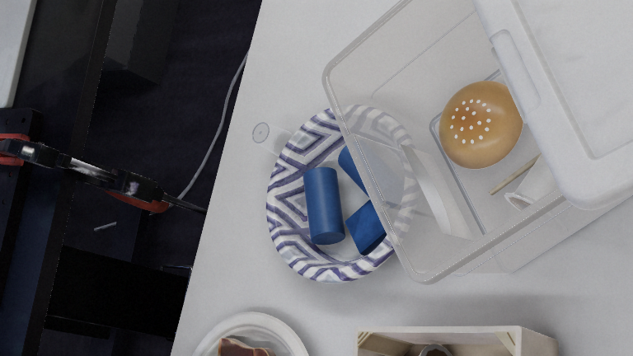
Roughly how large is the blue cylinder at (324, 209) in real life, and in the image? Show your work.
True size ≈ 6.6 cm
Opposite edges: (318, 167), (329, 244)
Apparent size = sqrt((329 - 318)^2 + (244 - 167)^2) = 78 px
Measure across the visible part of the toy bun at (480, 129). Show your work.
True size ≈ 6.8 cm
Opposite edges: (461, 88), (496, 163)
Apparent size = sqrt((496 - 461)^2 + (163 - 88)^2) = 83 px
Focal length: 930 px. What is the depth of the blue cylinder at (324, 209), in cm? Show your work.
Distance from the camera = focal length * true size / apparent size = 930 * 6.6 / 78 = 78.7 cm
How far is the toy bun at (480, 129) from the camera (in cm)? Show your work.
Distance from the camera = focal length * true size / apparent size = 930 * 6.8 / 83 = 76.2 cm
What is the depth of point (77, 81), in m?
0.84
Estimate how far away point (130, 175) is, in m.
0.83
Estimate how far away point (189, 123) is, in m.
2.10
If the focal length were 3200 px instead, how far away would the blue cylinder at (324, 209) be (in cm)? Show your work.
Distance from the camera = focal length * true size / apparent size = 3200 * 6.6 / 78 = 270.8 cm
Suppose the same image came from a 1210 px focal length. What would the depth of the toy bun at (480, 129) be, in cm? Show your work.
Distance from the camera = focal length * true size / apparent size = 1210 * 6.8 / 83 = 99.1 cm
